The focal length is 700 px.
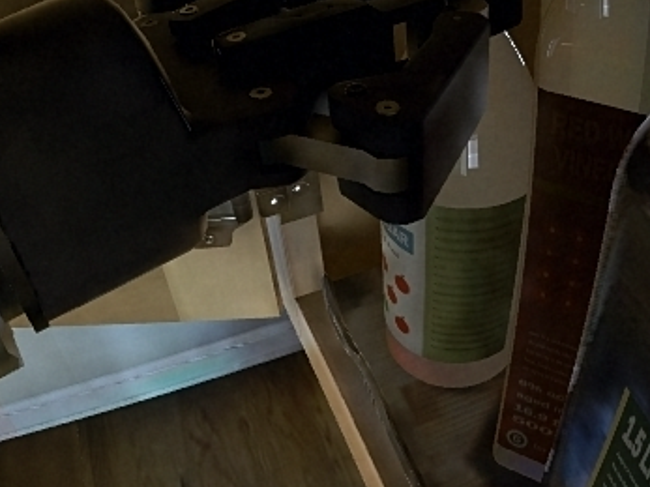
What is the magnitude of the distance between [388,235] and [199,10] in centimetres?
13.1

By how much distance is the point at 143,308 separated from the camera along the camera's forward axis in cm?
38.0

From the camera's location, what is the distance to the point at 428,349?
0.306 m

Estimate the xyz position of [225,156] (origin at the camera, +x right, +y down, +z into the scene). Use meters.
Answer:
(-0.022, -0.019, 0.153)

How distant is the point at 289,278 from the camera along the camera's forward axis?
1.225 feet

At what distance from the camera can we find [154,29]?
193 mm

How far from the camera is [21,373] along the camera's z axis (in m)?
1.917

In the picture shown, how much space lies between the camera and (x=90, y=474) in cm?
190.8

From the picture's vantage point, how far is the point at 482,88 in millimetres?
179

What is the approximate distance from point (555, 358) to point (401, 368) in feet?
0.367

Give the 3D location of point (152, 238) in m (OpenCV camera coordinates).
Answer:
(-0.038, -0.001, 0.154)

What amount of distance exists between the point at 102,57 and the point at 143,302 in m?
0.255

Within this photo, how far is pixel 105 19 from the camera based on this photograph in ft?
0.466

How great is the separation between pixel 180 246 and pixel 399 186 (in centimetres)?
5.4

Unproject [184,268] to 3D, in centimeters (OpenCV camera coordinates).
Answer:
(-7.3, 1.3, 35.9)

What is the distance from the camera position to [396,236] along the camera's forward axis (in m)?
0.277

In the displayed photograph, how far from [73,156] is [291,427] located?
76.26 inches
